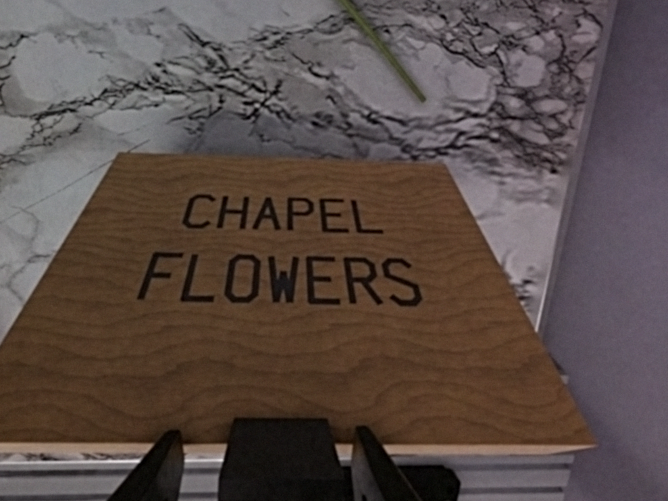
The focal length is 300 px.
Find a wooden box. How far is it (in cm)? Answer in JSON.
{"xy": [177, 264], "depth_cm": 13.2}
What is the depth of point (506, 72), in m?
0.222
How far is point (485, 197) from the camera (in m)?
0.244
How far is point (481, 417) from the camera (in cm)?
9.9
